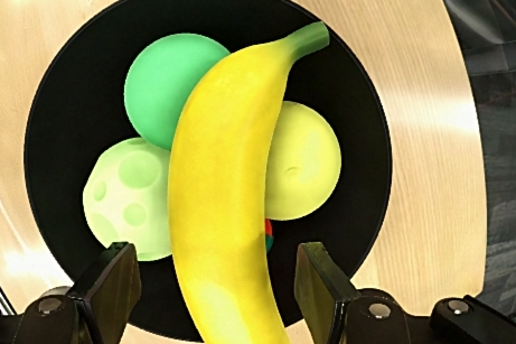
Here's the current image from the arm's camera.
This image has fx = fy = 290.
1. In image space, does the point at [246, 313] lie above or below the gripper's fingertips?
The point at [246, 313] appears below the gripper's fingertips in the shot.
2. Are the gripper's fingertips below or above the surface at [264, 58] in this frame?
In the frame, the gripper's fingertips are below the surface at [264, 58].
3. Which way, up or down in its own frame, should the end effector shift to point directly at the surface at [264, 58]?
Move up.
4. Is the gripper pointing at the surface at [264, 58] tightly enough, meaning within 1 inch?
No.
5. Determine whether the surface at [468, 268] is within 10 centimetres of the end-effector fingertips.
No.
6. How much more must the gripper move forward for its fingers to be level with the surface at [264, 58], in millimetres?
10 millimetres more.
